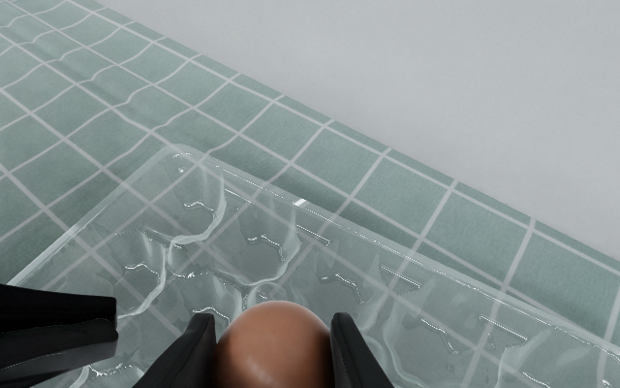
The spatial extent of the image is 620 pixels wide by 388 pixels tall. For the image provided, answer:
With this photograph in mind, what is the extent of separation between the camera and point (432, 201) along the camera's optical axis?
205mm

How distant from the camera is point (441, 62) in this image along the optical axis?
0.175 metres

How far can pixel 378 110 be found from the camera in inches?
8.74

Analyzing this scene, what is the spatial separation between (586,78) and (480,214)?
0.084 metres

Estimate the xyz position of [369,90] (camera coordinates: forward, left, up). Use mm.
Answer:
(216, -38, 65)

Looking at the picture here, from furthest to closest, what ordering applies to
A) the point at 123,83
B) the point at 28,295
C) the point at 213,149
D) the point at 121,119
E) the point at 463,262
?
the point at 123,83 → the point at 121,119 → the point at 213,149 → the point at 463,262 → the point at 28,295

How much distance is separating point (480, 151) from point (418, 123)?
3.9 cm

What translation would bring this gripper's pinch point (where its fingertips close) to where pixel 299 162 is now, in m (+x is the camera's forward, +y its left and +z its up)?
(0.118, -0.004, 0.065)

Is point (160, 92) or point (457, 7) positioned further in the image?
point (160, 92)

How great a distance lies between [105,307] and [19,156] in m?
0.180

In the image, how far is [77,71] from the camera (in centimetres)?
28.8

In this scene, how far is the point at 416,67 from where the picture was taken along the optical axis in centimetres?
18.6

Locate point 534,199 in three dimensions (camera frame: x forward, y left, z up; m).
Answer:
(0.194, -0.128, -0.003)

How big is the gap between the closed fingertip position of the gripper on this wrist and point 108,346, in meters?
0.059

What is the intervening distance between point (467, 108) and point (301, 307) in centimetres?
14.1

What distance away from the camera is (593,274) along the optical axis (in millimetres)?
177

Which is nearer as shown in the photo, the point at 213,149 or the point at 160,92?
the point at 213,149

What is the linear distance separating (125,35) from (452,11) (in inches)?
11.64

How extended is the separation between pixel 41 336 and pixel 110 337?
0.019 meters

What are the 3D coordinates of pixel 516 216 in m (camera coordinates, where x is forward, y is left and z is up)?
(0.198, -0.120, -0.013)

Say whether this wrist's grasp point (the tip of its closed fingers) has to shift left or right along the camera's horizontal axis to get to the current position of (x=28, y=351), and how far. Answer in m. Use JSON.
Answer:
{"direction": "left", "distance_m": 0.072}

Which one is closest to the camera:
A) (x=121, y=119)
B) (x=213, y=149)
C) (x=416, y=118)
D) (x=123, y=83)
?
(x=416, y=118)

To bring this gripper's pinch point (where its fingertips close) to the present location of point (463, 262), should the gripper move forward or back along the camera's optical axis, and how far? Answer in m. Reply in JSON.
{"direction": "forward", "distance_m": 0.076}

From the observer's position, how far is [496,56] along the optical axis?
0.157 metres

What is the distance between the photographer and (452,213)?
0.200m

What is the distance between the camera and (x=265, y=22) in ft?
0.764

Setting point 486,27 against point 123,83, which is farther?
point 123,83
